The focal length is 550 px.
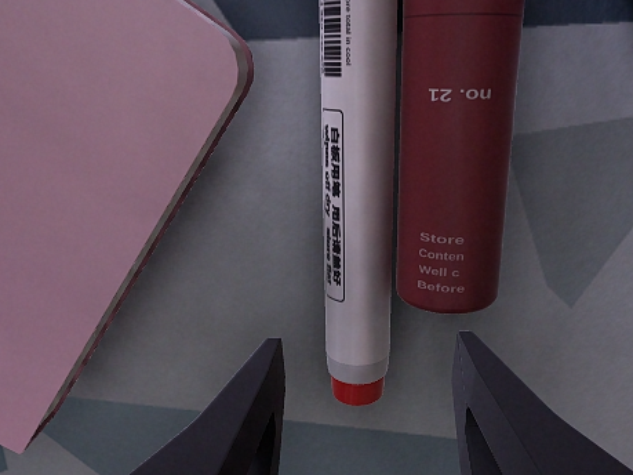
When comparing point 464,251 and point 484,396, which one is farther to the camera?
point 464,251

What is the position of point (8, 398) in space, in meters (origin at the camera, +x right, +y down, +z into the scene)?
(-0.065, 0.034, 0.120)

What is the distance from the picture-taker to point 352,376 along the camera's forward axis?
126mm

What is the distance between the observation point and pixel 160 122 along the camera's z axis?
0.10 metres

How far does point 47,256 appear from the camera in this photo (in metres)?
0.11

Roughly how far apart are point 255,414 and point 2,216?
6.2 cm

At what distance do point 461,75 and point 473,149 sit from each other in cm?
1.4

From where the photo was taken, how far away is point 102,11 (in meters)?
0.10

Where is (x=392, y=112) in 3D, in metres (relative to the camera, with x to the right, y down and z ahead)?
(0.015, -0.025, 0.111)

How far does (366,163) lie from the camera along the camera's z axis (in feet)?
0.36

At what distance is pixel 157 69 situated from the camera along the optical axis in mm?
97

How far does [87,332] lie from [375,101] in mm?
74

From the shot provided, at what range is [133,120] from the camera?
0.10 m

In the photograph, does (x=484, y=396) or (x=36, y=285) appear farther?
(x=36, y=285)

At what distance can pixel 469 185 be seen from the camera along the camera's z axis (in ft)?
0.34
